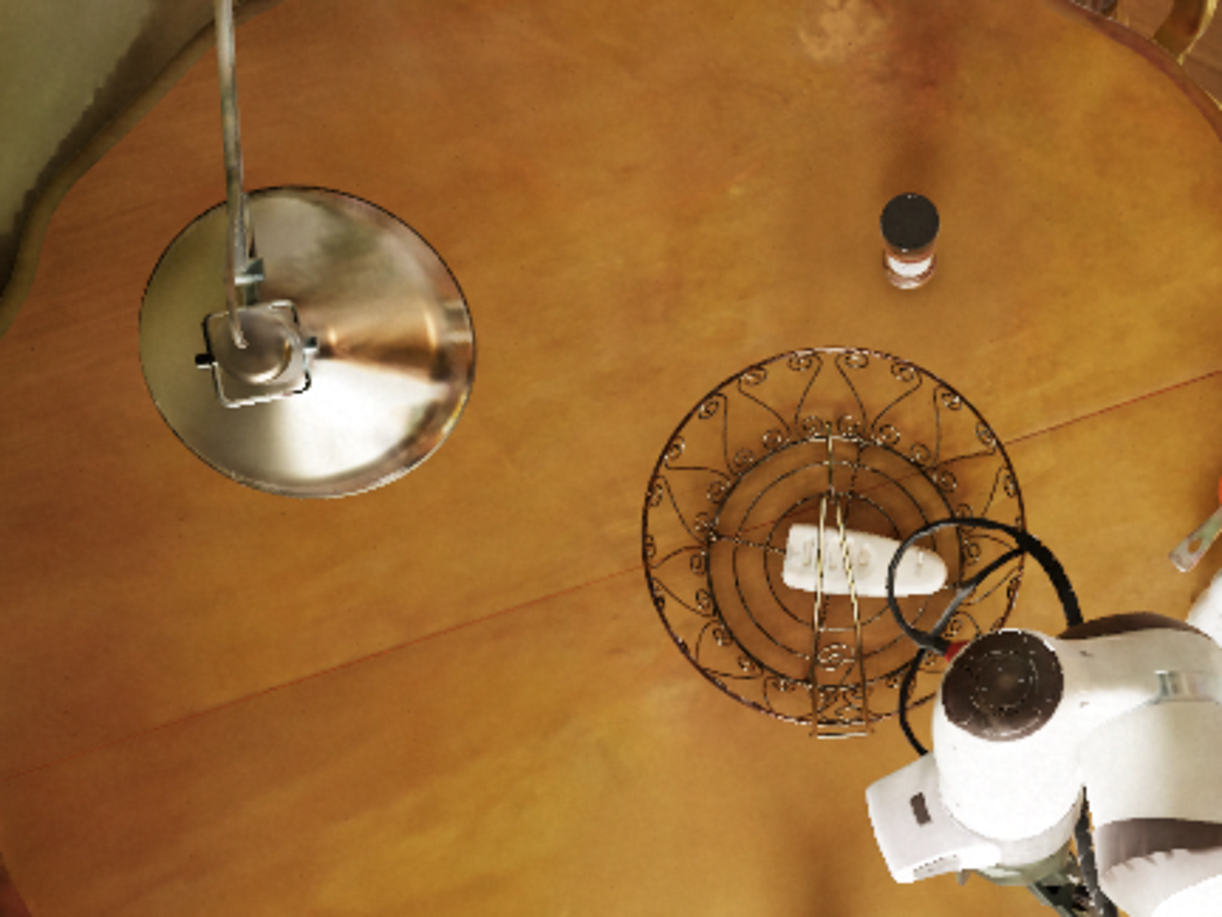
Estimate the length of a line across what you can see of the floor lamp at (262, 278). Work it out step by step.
Real size ~ 17.4 cm
Opposite edges: (144, 376), (360, 198)
Size in the image = sqrt((360 - 144)**2 + (376 - 198)**2) = 280 px
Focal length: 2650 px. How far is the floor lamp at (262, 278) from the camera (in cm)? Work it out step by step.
Depth = focal length * real size / size in the image = 2650 * 17.4 / 280 = 164.7 cm
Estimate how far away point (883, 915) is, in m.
2.135
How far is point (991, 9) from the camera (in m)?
2.280
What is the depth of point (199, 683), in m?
2.161
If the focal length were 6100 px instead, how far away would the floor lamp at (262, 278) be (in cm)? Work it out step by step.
Depth = focal length * real size / size in the image = 6100 * 17.4 / 280 = 379.1 cm
